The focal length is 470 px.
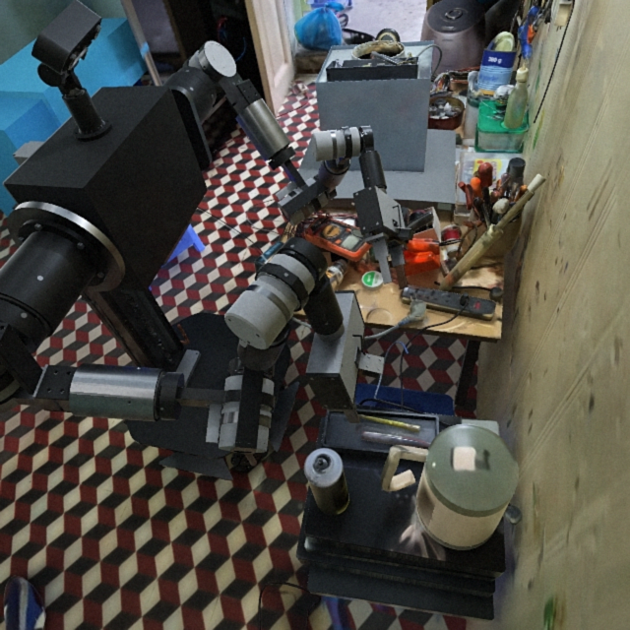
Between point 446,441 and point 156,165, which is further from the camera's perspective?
point 156,165

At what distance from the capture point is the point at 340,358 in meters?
0.581

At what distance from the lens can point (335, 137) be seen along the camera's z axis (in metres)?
0.910

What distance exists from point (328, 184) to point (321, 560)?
84.9cm

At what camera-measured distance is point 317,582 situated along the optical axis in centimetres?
101.5

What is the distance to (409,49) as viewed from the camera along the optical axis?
144.9 centimetres

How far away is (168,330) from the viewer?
1.498 m

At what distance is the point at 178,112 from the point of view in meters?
0.976

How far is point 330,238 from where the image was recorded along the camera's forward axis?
1280 mm

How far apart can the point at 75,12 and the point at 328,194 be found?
2.222 ft

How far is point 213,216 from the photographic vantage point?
260.6cm

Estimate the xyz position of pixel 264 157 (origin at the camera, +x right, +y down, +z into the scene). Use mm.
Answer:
(-131, -407, 1213)

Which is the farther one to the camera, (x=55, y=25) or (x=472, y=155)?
(x=472, y=155)

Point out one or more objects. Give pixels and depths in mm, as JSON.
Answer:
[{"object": "cream electric kettle", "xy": [469, 491], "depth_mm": 727}, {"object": "blue slipper", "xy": [25, 609], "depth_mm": 1434}]

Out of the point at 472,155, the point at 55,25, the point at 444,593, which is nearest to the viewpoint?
the point at 55,25

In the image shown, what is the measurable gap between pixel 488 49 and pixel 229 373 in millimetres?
1401

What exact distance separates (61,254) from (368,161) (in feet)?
1.890

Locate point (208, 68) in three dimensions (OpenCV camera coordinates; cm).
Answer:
(-25.8, -59.5, 113.0)
